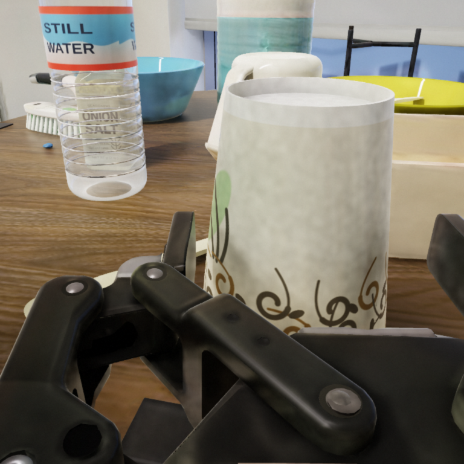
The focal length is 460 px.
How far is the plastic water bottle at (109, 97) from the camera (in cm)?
32.6
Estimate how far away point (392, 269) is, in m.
0.271
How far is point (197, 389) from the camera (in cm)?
10.0
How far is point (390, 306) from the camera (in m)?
0.238
